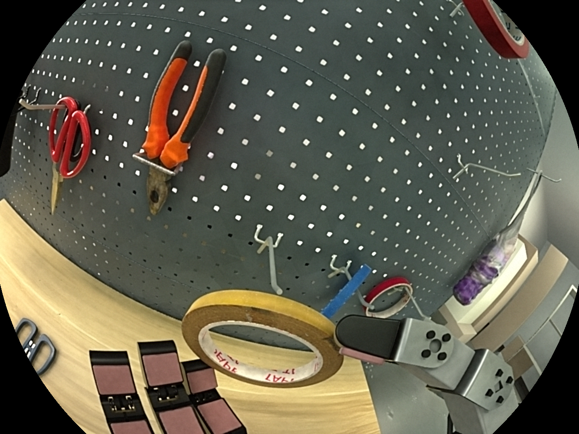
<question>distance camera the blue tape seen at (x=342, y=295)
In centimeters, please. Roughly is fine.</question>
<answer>17</answer>
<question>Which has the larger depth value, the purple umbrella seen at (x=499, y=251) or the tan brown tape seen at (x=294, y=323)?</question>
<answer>purple umbrella</answer>
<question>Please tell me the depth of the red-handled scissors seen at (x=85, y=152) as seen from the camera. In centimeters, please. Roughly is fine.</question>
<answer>12</answer>
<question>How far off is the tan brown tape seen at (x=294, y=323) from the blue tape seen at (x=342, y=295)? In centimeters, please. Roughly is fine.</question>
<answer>10</answer>
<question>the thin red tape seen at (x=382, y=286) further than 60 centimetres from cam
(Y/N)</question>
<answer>N</answer>
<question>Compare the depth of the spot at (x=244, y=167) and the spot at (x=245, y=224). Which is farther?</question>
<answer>spot at (x=245, y=224)</answer>
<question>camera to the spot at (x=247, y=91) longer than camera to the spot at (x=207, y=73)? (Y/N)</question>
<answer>Y</answer>
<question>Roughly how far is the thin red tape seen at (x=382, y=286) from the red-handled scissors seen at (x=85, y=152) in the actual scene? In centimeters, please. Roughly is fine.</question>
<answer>41</answer>
